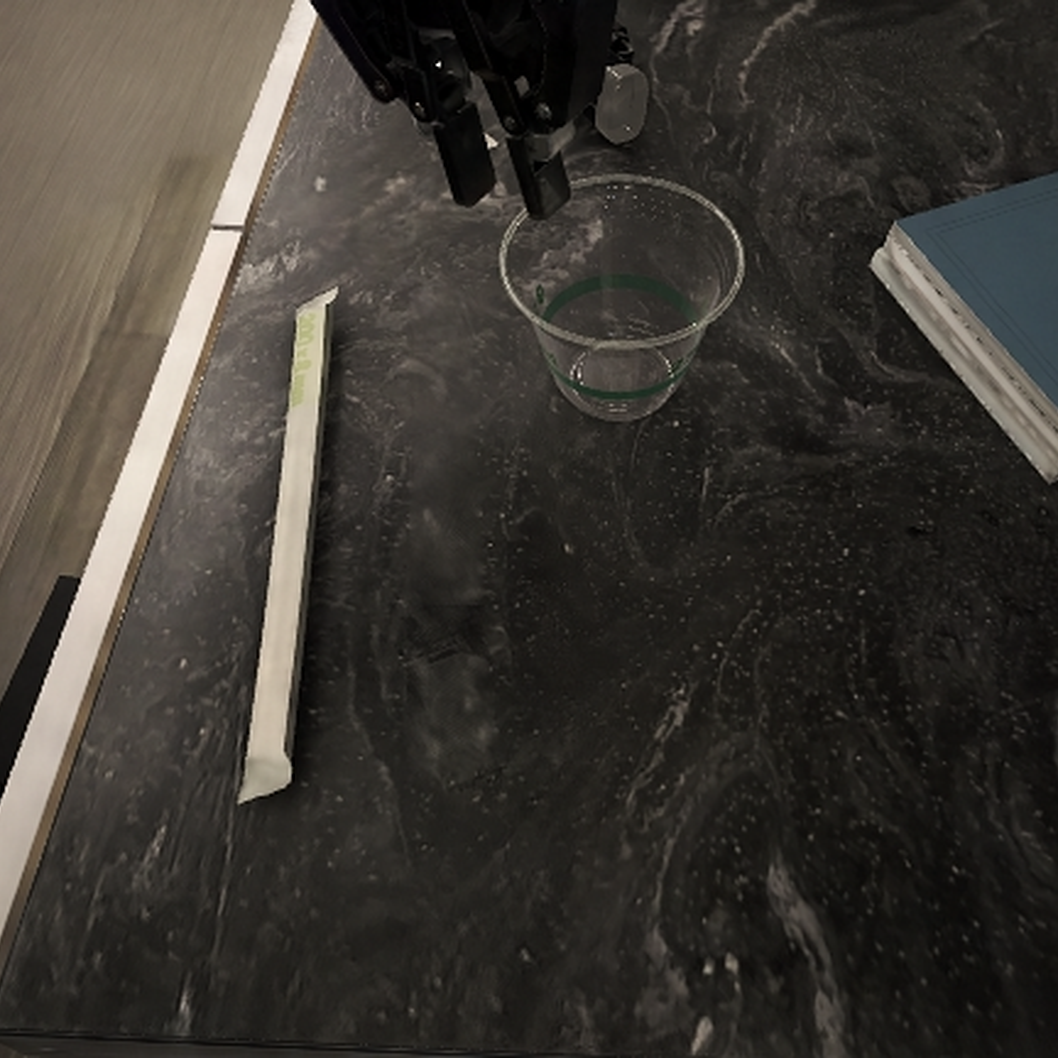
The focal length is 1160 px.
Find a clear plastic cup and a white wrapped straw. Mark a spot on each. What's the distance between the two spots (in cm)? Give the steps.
Clear plastic cup: at (640, 373), depth ≈ 47.4 cm
White wrapped straw: at (314, 336), depth ≈ 51.8 cm
Offset in the image plane ≈ 14.8 cm
Depth offset = 51.8 − 47.4 = 4.4 cm
Straight-line distance = √(offset in the image plane² + depth offset²) = √(14.8² + 4.4²) = 15.4 cm
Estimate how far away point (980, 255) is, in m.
0.554
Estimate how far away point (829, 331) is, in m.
0.558
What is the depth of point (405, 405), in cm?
51.7
